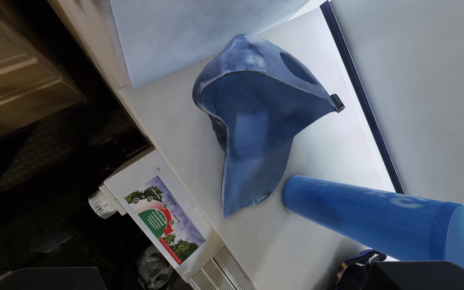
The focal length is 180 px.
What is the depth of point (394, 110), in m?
0.345
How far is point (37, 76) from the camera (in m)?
0.470
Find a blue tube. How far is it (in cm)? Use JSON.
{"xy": [388, 230], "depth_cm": 19.5}
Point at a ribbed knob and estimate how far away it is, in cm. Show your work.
Pixel: (102, 211)
Edge pixels: (90, 195), (107, 217)
Apparent size = sqrt((107 - 90)^2 + (217 - 195)^2) = 28 px
True size ≈ 5.9 cm
Depth = focal length * true size / apparent size = 180 * 5.9 / 28 = 37.9 cm
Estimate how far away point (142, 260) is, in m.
0.902
